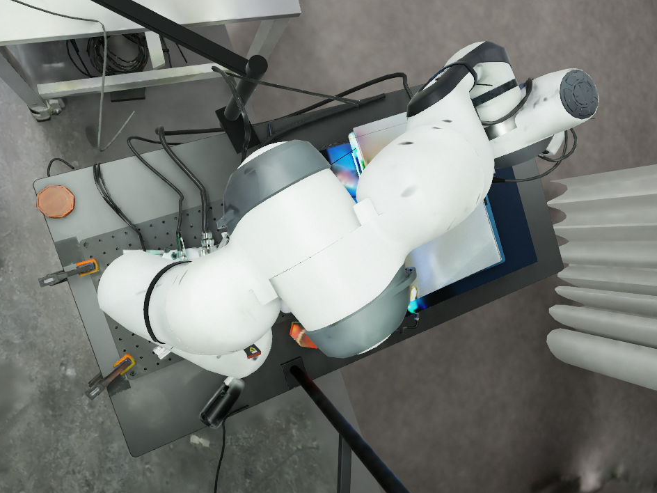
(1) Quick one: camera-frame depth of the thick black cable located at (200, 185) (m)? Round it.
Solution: roughly 1.1m
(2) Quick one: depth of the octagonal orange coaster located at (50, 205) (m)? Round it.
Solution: roughly 1.0m
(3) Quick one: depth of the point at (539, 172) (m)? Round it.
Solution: roughly 2.4m
